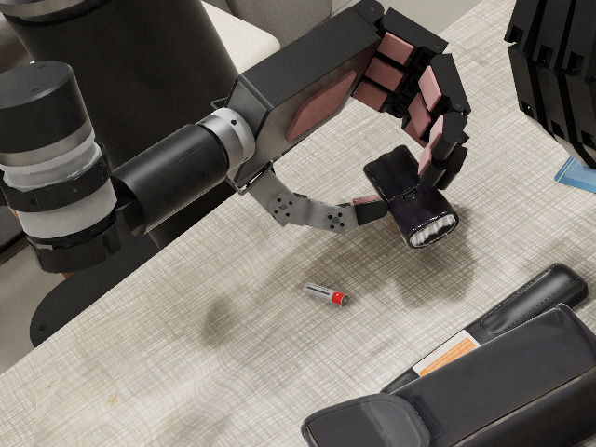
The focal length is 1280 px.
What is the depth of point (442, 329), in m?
1.05
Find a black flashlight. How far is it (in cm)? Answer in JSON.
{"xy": [415, 228], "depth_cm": 104.4}
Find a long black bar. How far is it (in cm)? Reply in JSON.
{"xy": [553, 277], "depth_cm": 102.0}
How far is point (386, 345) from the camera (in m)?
1.06
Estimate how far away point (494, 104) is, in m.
1.21
